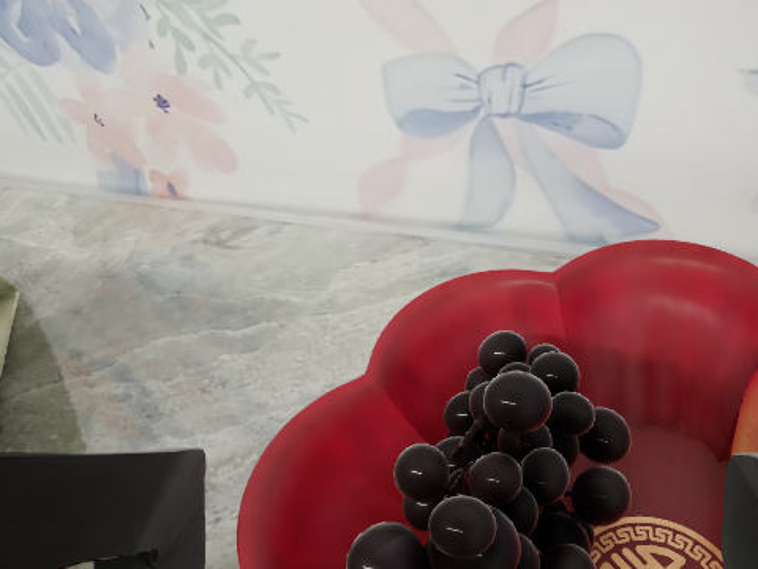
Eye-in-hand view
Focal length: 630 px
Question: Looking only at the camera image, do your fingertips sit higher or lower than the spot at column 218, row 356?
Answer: lower

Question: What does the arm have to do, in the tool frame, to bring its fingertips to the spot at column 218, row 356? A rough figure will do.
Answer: left by 0.12 m / down by 0.03 m / forward by 0.24 m

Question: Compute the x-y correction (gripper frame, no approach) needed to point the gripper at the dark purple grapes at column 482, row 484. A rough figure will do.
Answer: right by 0.01 m / down by 0.03 m

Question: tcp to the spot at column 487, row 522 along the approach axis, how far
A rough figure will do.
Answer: 0.05 m

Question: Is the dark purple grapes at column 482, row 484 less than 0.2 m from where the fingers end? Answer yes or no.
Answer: yes

